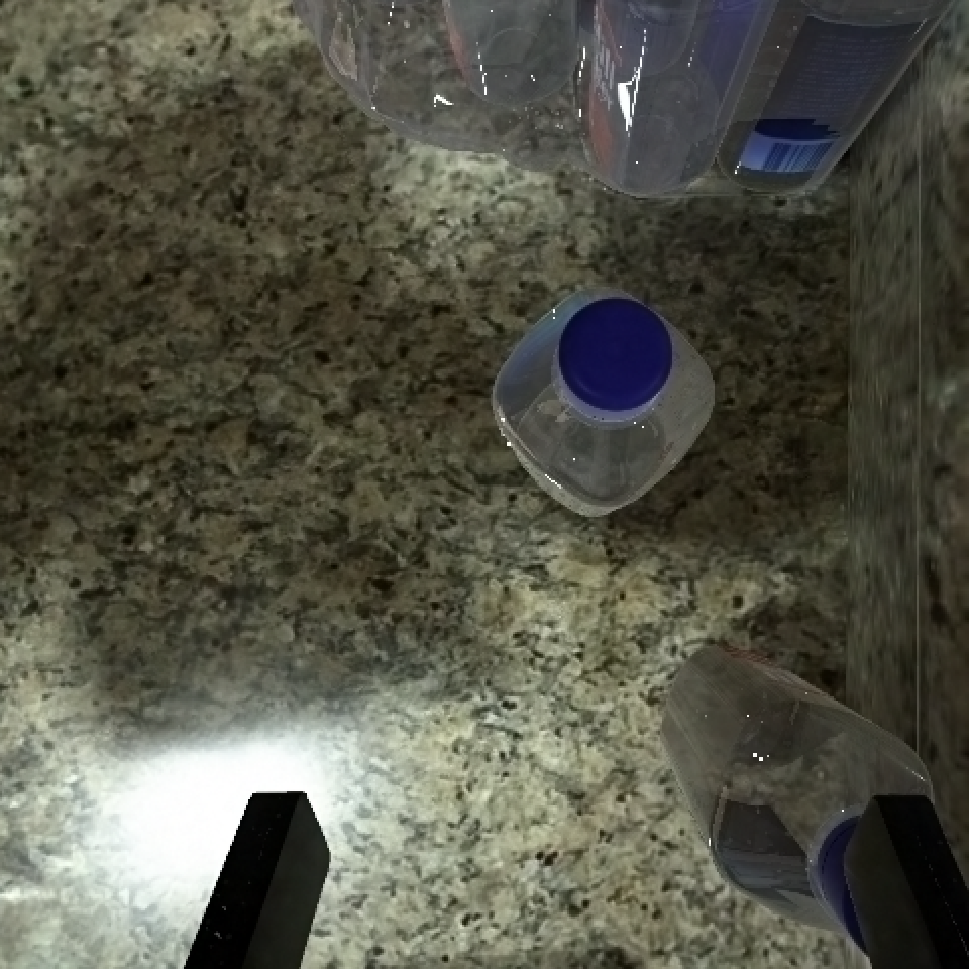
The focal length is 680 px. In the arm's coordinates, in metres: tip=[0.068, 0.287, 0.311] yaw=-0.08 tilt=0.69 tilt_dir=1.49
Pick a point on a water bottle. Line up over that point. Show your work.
Water bottle: pixel (661, 29)
Spot straight below the gripper: (570, 610)
Gap right in the image ~ 0.029 m
Gap up in the image ~ 0.211 m
Image right, in the arm's axes = (cos(yaw), sin(yaw)) = (cos(-0.08), sin(-0.08)) = (0.997, -0.080)
Image up, in the arm's axes = (-sin(yaw), cos(yaw)) = (0.080, 0.997)
Move = gap right * image right + gap up * image up = 0.029 * (0.997, -0.080) + 0.211 * (0.080, 0.997) = (0.046, 0.208) m
Target = tip + move = (0.068, 0.287) + (0.046, 0.208) = (0.114, 0.495) m
Length of the move = sqrt(0.046**2 + 0.208**2) = 0.213 m
Already lined up (within 0.02 m)? 0.213 >= 0.02, so no
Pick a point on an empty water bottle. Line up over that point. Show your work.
Empty water bottle: pixel (754, 808)
Spot straight below the gripper: (570, 610)
Gap right in the image ~ 0.053 m
Gap up in the image ~ -0.043 m
Image right, in the arm's axes = (cos(yaw), sin(yaw)) = (cos(-0.08), sin(-0.08)) = (0.997, -0.080)
Image up, in the arm's axes = (-sin(yaw), cos(yaw)) = (0.080, 0.997)
Move = gap right * image right + gap up * image up = 0.053 * (0.997, -0.080) + (-0.043) * (0.080, 0.997) = (0.049, -0.047) m
Target = tip + move = (0.068, 0.287) + (0.049, -0.047) = (0.117, 0.240) m
Length of the move = sqrt(0.049**2 + (-0.047)**2) = 0.068 m
Already lined up (within 0.02 m)? 0.068 >= 0.02, so no
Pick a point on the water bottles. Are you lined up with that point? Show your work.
Water bottles: pixel (792, 138)
Spot straight below the gripper: (570, 610)
Gap right in the image ~ 0.097 m
Gap up in the image ~ 0.213 m
Image right, in the arm's axes = (cos(yaw), sin(yaw)) = (cos(-0.08), sin(-0.08)) = (0.997, -0.080)
Image up, in the arm's axes = (-sin(yaw), cos(yaw)) = (0.080, 0.997)
Move = gap right * image right + gap up * image up = 0.097 * (0.997, -0.080) + 0.213 * (0.080, 0.997) = (0.114, 0.205) m
Target = tip + move = (0.068, 0.287) + (0.114, 0.205) = (0.182, 0.492) m
Length of the move = sqrt(0.114**2 + 0.205**2) = 0.235 m
Lined up (within 0.02 m)? 0.235 >= 0.02, so no
